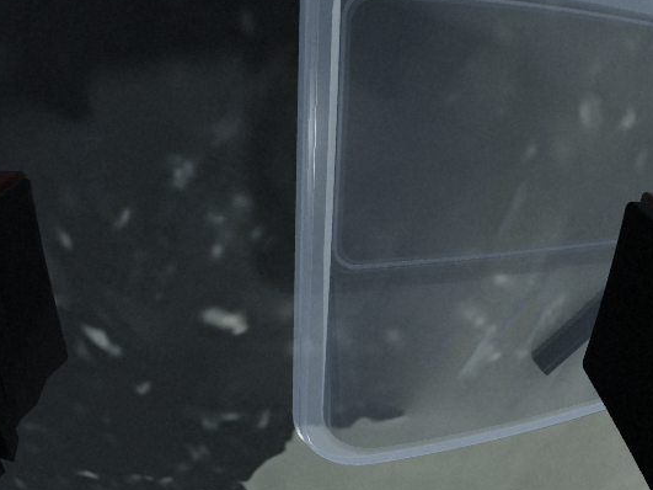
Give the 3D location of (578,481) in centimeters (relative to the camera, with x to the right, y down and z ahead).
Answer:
(13.0, 12.4, 24.8)

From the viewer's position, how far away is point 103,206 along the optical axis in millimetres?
135

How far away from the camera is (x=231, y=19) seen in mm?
123

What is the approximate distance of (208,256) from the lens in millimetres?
148

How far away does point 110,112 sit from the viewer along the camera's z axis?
0.412 ft

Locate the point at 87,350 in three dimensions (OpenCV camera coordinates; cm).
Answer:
(-7.1, 3.2, 15.3)

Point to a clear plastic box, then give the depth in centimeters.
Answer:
(454, 296), 15.7 centimeters

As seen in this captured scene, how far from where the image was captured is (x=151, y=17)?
118mm

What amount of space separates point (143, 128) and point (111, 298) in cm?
5.0

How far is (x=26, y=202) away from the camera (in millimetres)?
58

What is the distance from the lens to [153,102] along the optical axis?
12.7cm

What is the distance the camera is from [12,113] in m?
0.119
